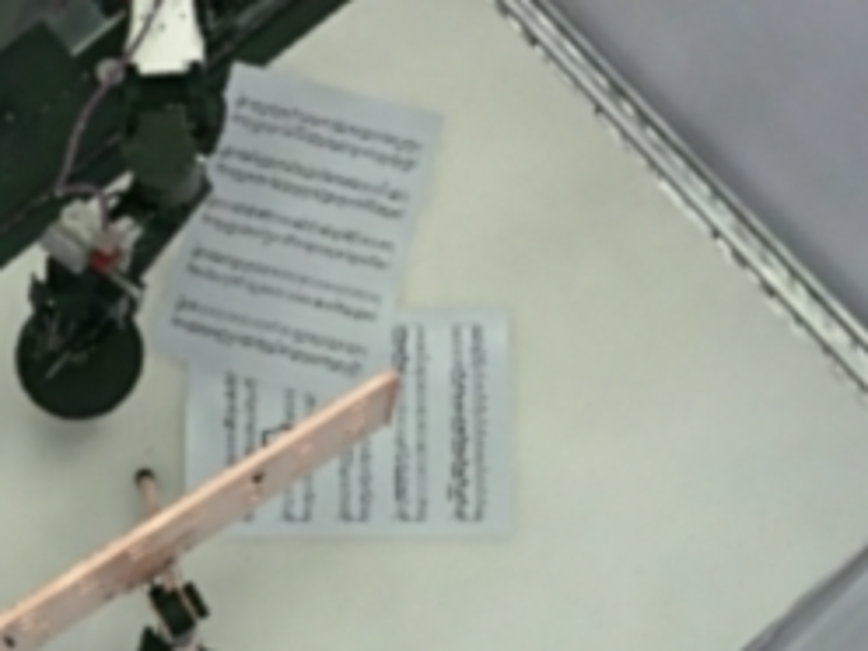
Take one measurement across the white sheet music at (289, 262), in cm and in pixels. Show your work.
Actual size ~ 29.5 cm
Edges: (258, 381), (335, 87)
Apparent size = sqrt((335 - 258)**2 + (381 - 87)**2) = 304 px
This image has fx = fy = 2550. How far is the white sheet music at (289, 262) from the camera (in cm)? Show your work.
Depth = focal length * actual size / apparent size = 2550 * 29.5 / 304 = 247.5 cm
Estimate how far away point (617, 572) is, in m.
2.311
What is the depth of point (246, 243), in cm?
239.8
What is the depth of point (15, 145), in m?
2.425
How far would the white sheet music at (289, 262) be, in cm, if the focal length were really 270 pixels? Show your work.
Depth = focal length * actual size / apparent size = 270 * 29.5 / 304 = 26.2 cm
